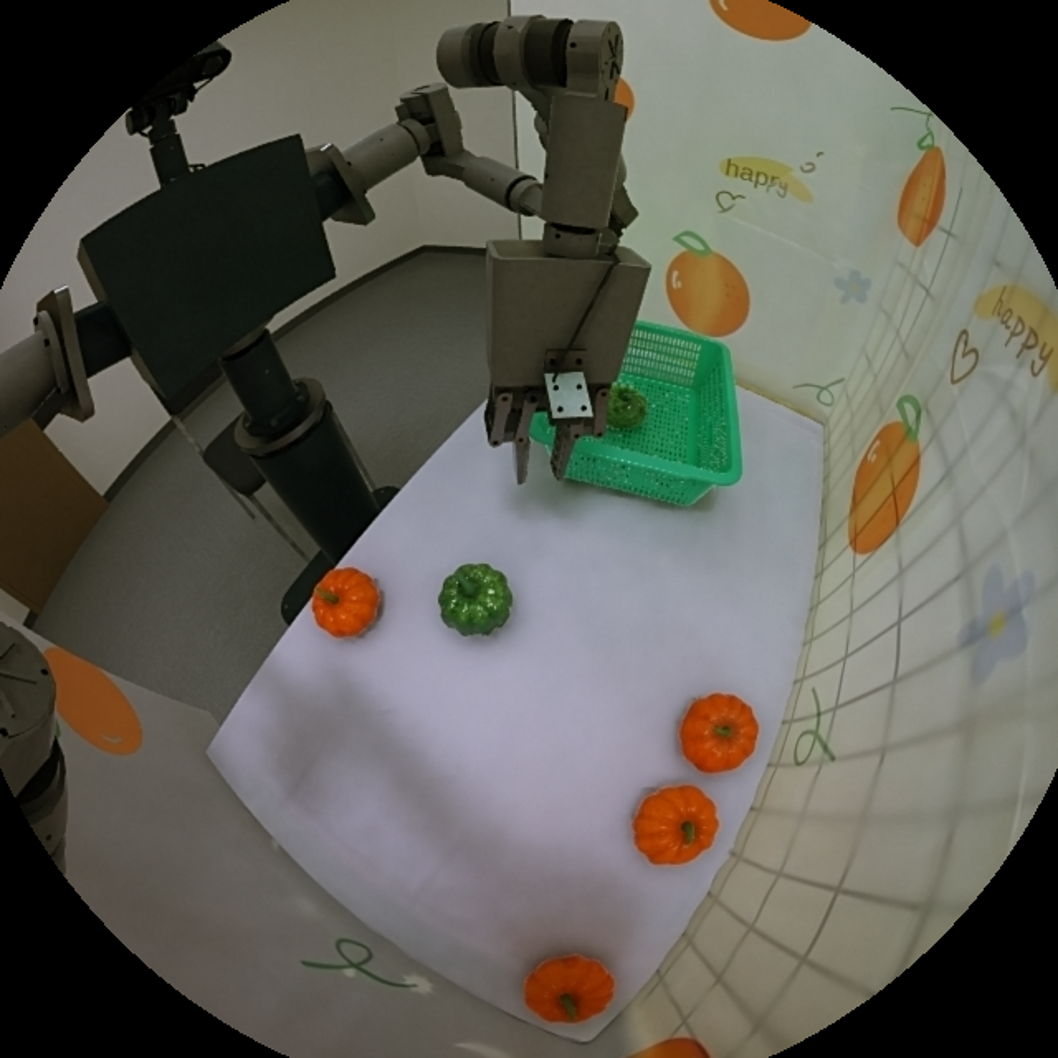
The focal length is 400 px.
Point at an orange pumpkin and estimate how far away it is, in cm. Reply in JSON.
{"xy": [711, 744], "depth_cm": 31.1}
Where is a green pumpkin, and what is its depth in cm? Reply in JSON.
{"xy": [475, 612], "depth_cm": 39.8}
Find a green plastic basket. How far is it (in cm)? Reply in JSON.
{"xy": [705, 407], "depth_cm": 58.1}
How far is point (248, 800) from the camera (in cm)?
31.1
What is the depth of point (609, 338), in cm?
23.9
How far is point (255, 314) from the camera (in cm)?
34.6
